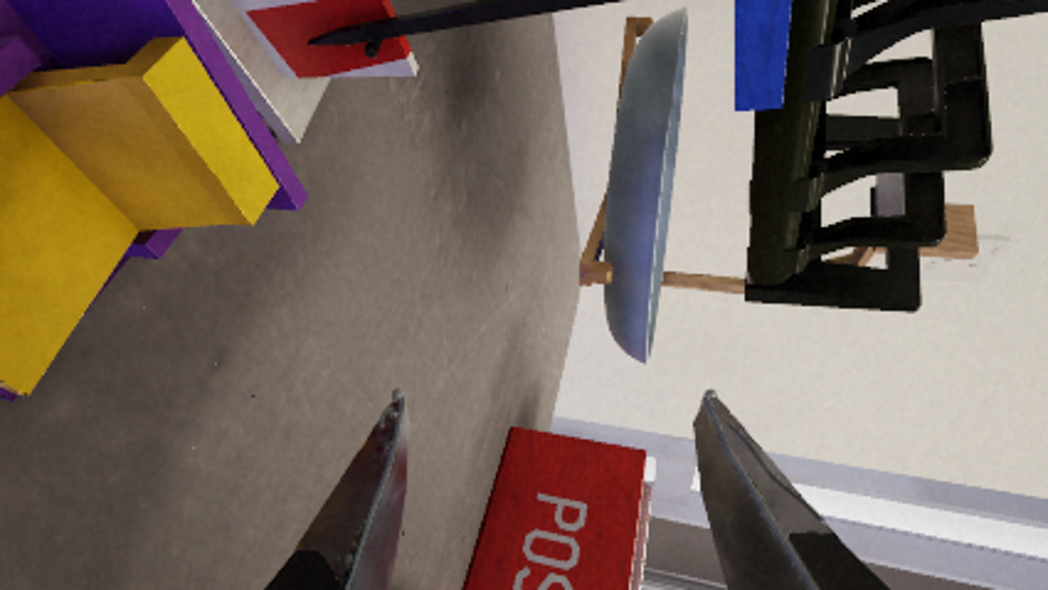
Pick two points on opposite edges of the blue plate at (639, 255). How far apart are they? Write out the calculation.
Actual span ≈ 16.3 cm
Edges: (622, 350), (659, 17)
Apparent span = √((659 − 622)² + (350 − 17)²) = 335 px
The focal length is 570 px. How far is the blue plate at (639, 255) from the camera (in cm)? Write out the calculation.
Depth = focal length × actual span / apparent span = 570 × 16.3 / 335 = 27.7 cm
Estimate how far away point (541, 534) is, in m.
0.53
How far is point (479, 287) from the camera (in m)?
0.47
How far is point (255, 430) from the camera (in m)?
0.23
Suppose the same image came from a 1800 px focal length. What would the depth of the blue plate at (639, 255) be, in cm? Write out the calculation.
Depth = focal length × actual span / apparent span = 1800 × 16.3 / 335 = 87.6 cm
